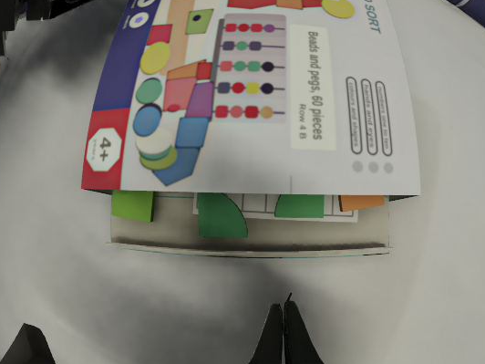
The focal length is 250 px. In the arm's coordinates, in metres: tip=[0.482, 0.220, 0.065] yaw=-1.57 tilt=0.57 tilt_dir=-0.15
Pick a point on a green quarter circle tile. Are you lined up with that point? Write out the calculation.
Green quarter circle tile: pixel (213, 216)
Where the gripper would land: (276, 287)
Gap right in the picture ≈ -0.032 m
Gap up in the picture ≈ 0.038 m
Picture right, in the arm's axes = (cos(yaw), sin(yaw)) = (cos(-1.57), sin(-1.57)) = (0.001, -1.000)
Picture up, in the arm's axes = (-sin(yaw), cos(yaw)) = (1.000, 0.001)
Move = gap right × picture right + gap up × picture up = -0.032 × (0.001, -1.000) + 0.038 × (1.000, 0.001) = (0.038, 0.032) m
Target = tip + move = (0.482, 0.220) + (0.038, 0.032) = (0.520, 0.252) m
Distance to move = √(0.038² + 0.032²) = 0.050 m
Lined up (within 0.02 m)? 0.050 ≥ 0.02, so no
